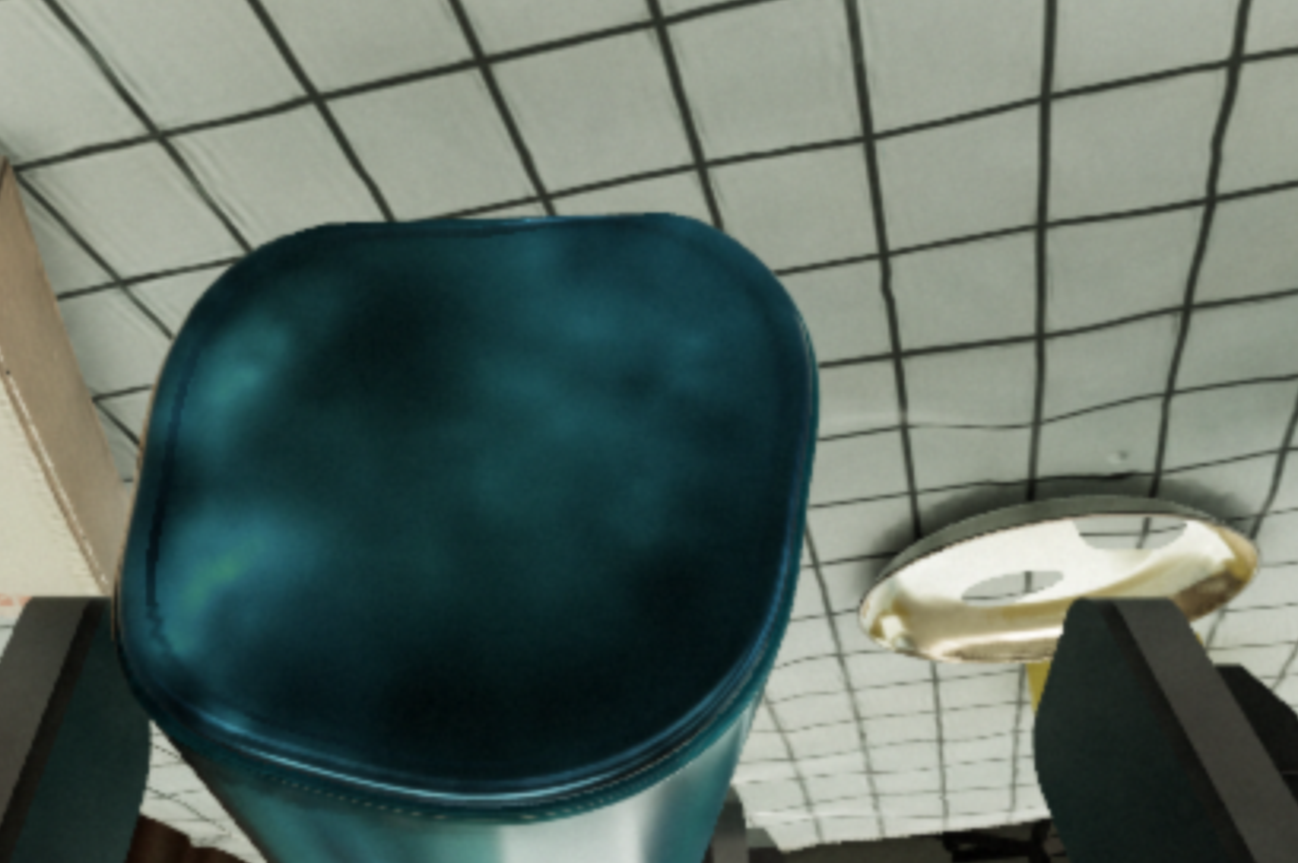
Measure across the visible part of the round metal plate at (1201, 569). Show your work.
Physical size ≈ 13.5 cm
Edge pixels: (860, 625), (1242, 529)
Apparent size = sqrt((1242 - 860)^2 + (625 - 529)^2) = 394 px
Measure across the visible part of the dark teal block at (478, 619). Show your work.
Physical size ≈ 4.5 cm
Edge pixels: (121, 548), (767, 677)
Apparent size = sqrt((767 - 121)^2 + (677 - 548)^2) = 659 px
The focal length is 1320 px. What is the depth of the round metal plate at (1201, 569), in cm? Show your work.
Depth = focal length * physical size / apparent size = 1320 * 13.5 / 394 = 45.2 cm
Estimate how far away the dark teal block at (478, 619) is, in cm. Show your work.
Depth = focal length * physical size / apparent size = 1320 * 4.5 / 659 = 9.0 cm
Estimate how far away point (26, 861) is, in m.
0.090
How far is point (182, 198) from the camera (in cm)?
31.3
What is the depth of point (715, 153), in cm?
30.2
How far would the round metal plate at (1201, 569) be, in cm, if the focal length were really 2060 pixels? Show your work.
Depth = focal length * physical size / apparent size = 2060 * 13.5 / 394 = 70.6 cm
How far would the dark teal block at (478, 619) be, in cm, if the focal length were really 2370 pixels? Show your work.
Depth = focal length * physical size / apparent size = 2370 * 4.5 / 659 = 16.2 cm
